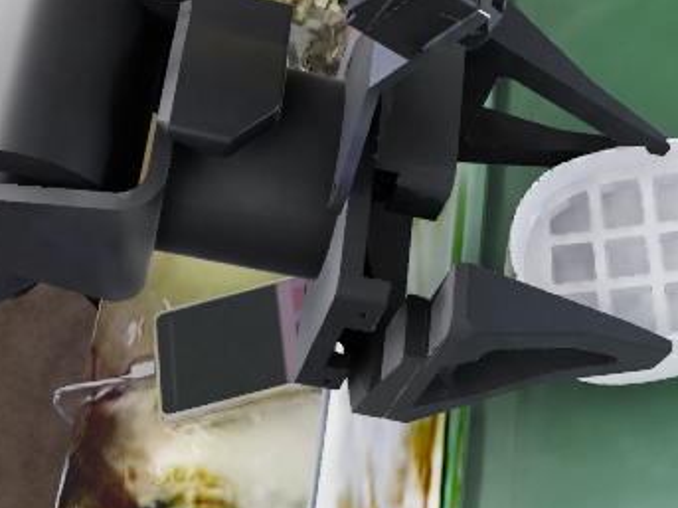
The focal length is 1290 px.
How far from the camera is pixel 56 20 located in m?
0.337

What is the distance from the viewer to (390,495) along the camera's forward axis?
403mm

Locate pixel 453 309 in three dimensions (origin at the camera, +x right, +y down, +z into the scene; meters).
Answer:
(0.029, 0.014, 0.317)

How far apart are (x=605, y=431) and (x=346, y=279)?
131 millimetres

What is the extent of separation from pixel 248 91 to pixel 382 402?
9.4 centimetres

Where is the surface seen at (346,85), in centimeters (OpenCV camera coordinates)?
(0.2, -4.4, 34.8)

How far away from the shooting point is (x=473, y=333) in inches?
12.48

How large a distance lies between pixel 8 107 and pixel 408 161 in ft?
0.326

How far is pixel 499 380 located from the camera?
1.195 feet

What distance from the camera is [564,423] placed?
1.342 feet

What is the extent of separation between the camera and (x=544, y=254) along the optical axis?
39.2cm

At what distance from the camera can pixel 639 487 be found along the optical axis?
39.2 cm

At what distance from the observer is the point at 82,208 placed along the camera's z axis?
0.320m

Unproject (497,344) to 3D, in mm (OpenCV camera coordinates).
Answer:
(41, 24, 328)

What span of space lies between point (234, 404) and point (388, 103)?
19.45 inches

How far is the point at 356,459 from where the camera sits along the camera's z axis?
0.412 m
